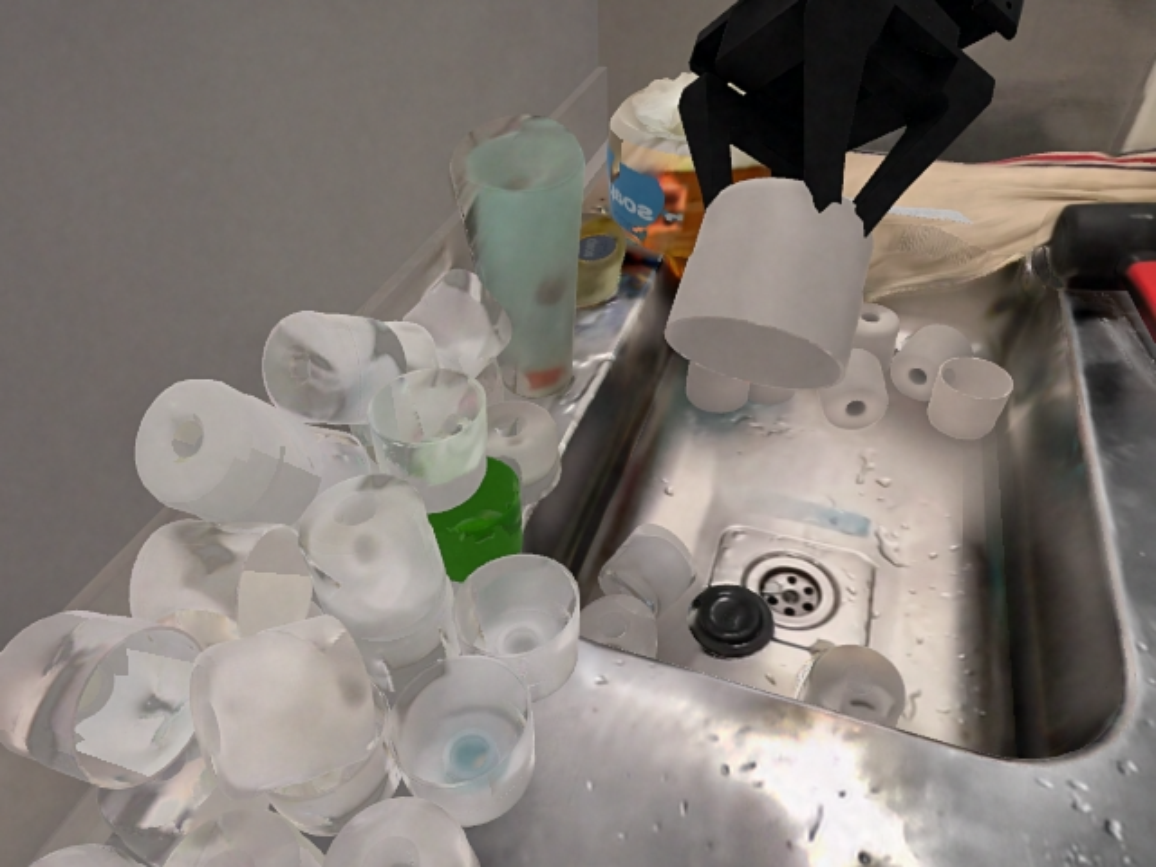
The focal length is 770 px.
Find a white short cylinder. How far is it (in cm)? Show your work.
Location: (770, 307)
Edge pixels: (688, 260), (863, 303)
Size in the image = √((863 - 688)² + (303 - 260)²) = 180 px
Real size ≈ 5.7 cm
Distance from the camera = focal length × real size / size in the image = 770 × 5.7 / 180 = 24.4 cm
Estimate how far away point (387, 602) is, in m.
0.353
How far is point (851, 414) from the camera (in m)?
0.706
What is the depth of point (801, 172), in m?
0.303
